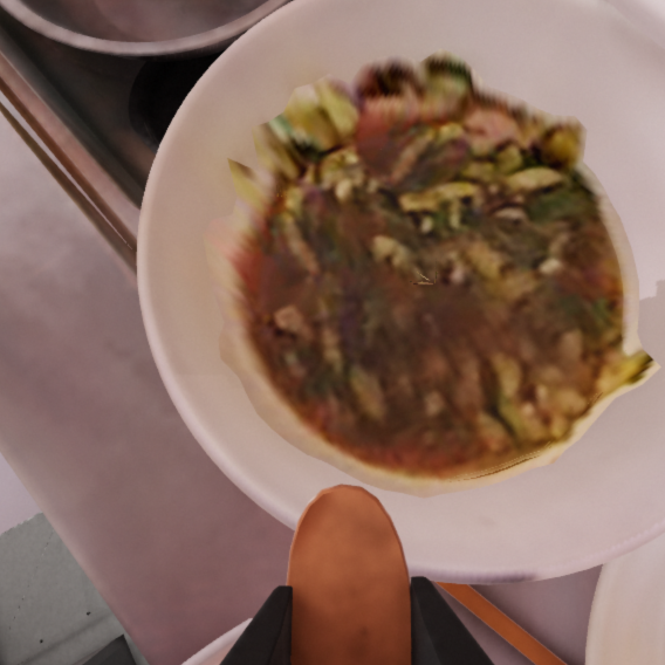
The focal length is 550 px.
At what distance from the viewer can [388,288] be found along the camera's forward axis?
200mm

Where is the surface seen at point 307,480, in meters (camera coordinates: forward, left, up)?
(0.160, 0.007, -0.042)

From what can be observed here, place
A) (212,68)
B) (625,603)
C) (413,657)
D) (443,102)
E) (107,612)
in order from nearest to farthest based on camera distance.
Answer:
1. (413,657)
2. (212,68)
3. (625,603)
4. (443,102)
5. (107,612)

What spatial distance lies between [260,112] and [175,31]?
39.7cm

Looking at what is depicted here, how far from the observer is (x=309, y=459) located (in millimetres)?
173

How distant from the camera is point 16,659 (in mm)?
710

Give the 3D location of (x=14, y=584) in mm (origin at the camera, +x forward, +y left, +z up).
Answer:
(729, 411, -325)

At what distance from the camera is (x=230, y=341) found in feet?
0.60

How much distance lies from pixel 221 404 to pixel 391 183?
0.11 m

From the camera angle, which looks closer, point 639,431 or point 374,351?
point 639,431

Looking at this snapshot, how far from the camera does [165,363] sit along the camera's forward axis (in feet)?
0.47

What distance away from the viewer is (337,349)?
19.6 cm

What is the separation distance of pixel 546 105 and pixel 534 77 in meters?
0.01

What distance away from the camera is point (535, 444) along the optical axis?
0.19 m

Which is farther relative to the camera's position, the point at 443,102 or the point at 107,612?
the point at 107,612

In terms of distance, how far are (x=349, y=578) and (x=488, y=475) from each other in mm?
93

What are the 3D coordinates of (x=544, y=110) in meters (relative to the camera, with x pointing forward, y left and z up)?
(0.197, -0.078, 0.081)

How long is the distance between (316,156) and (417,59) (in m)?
0.05

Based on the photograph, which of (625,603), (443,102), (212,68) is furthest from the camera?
(443,102)

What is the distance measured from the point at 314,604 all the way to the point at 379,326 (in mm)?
109

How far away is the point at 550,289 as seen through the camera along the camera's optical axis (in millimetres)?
197

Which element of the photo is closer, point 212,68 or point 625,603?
point 212,68

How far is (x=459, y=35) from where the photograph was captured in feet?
0.61
